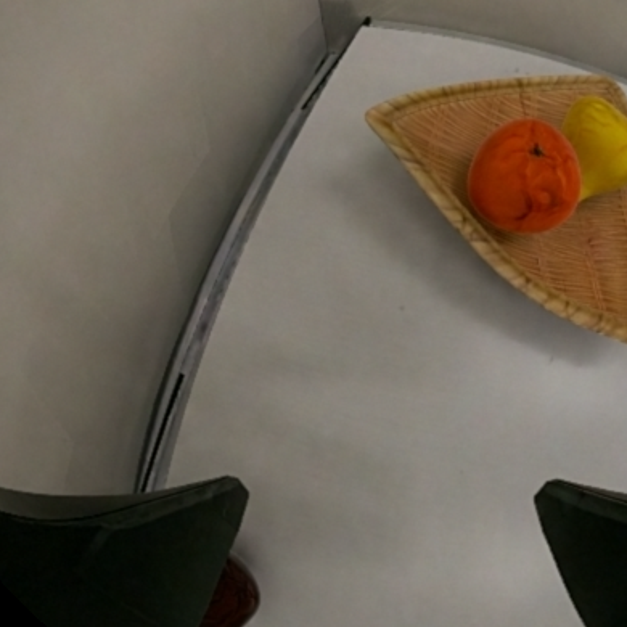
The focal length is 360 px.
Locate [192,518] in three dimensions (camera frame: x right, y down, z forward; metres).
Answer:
(-0.034, 0.055, 0.083)

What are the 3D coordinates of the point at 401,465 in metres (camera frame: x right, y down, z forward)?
(0.048, 0.095, 0.203)

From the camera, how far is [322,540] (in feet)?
0.663

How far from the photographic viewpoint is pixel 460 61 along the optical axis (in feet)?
0.862

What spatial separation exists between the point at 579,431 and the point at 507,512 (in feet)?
0.228

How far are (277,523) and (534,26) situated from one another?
19.91 inches

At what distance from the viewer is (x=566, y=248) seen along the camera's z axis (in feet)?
0.615

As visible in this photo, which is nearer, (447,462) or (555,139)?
(555,139)

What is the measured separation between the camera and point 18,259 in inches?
5.75

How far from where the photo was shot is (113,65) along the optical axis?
0.151 m

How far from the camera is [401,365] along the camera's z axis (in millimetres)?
217

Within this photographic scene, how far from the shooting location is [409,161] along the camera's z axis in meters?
0.173

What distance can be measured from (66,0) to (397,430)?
302mm

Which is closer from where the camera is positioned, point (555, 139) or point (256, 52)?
point (555, 139)

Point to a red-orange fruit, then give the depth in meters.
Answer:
[532,192], 0.139 meters

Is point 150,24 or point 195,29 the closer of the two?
point 150,24

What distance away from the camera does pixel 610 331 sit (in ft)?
0.475

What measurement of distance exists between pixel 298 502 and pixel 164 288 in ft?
0.607
